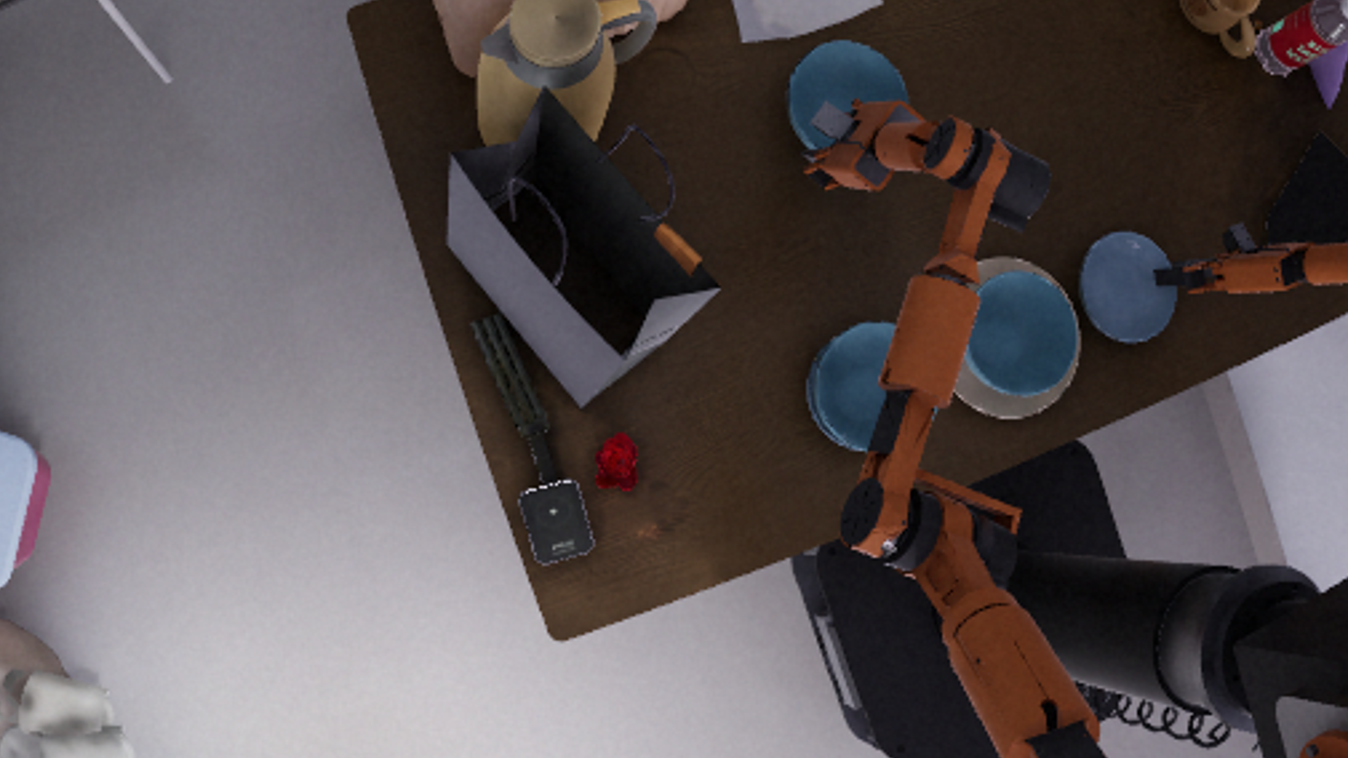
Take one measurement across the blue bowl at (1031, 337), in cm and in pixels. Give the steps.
True span ≈ 14.1 cm
Edge pixels: (1013, 394), (1033, 272)
Span in pixels = √((1033 − 1013)² + (394 − 272)²) = 124 px
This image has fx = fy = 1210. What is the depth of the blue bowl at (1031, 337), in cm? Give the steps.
Depth = focal length × true span ÷ span in pixels = 1210 × 14.1 ÷ 124 = 137.6 cm
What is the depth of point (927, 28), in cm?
144.6
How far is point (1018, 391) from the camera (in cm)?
133.4
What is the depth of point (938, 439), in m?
1.362
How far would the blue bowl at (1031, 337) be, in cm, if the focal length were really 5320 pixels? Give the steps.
Depth = focal length × true span ÷ span in pixels = 5320 × 14.1 ÷ 124 = 604.9 cm
